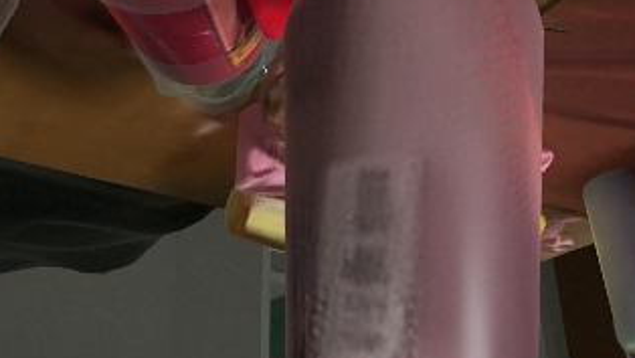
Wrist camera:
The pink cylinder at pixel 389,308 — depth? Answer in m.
I'd estimate 0.12 m.
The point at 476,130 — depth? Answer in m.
I'd estimate 0.13 m.
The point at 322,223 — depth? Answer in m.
I'd estimate 0.13 m.
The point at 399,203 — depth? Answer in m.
I'd estimate 0.12 m.
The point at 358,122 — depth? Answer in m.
I'd estimate 0.13 m.
